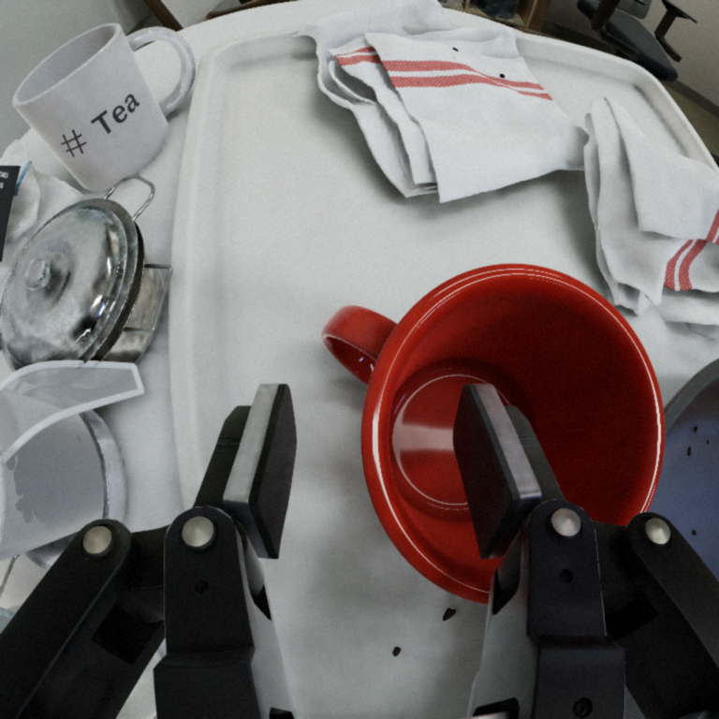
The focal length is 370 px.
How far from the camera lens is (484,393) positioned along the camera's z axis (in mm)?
82

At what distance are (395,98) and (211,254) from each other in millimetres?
146

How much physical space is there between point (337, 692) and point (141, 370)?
19.4cm

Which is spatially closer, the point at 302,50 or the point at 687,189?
the point at 687,189

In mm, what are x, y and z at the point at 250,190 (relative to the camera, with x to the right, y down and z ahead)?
(-63, -97, 191)

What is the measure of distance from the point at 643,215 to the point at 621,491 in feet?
0.457

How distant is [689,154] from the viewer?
217 mm

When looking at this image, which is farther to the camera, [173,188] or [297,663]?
[173,188]

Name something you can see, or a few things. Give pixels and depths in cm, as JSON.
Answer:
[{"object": "white mug", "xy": [65, 98], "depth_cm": 11.9}, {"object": "pot lid", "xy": [72, 301], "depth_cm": 12.5}, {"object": "round metal cookware", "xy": [122, 212], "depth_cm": 14.5}]

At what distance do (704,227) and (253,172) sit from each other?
0.271m

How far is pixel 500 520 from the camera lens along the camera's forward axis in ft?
0.199

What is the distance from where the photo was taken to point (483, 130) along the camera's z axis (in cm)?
18.6

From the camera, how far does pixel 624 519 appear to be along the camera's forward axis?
0.078 metres

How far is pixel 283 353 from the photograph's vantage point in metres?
0.169

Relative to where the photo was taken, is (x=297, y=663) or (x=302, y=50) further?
(x=302, y=50)

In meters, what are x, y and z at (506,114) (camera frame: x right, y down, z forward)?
(0.097, -0.161, 0.192)

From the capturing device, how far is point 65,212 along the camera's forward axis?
0.147 meters

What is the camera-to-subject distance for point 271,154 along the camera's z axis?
19.8 centimetres
